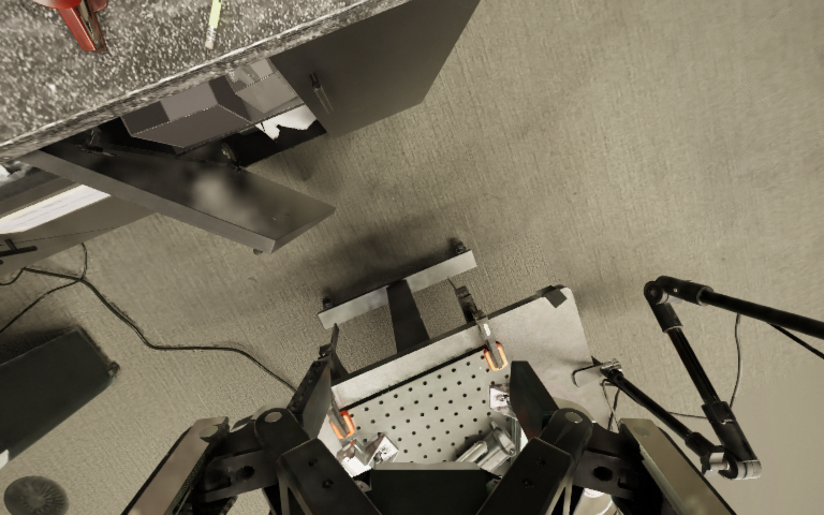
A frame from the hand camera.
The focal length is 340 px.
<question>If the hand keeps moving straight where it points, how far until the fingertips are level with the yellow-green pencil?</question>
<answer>8.2 in</answer>
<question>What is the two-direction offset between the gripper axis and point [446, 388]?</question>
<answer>Right 2.1 in; down 9.1 in</answer>
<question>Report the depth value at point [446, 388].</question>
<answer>21.5 in</answer>
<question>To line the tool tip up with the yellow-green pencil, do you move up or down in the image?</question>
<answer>Up</answer>
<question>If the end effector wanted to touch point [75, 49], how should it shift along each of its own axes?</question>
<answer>Left 12.9 in; up 8.6 in; forward 7.9 in</answer>
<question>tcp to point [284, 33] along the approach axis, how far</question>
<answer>8.8 in</answer>
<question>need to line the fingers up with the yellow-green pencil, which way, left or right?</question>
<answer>Left</answer>
